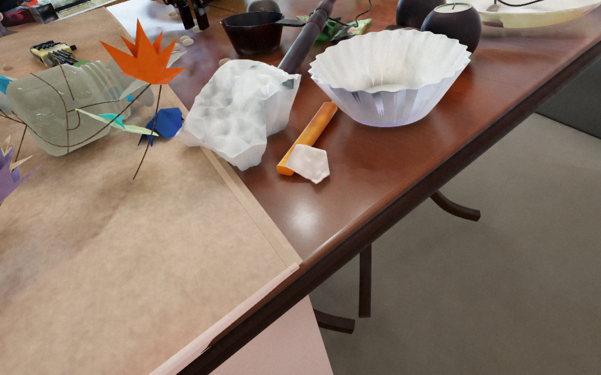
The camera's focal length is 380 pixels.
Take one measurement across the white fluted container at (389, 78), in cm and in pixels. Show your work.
True size ≈ 12.6 cm
Opposite edges: (311, 78), (456, 78)
Apparent size = 456 - 311 = 145 px
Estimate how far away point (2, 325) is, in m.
0.246
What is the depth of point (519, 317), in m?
1.003
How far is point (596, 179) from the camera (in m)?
1.340
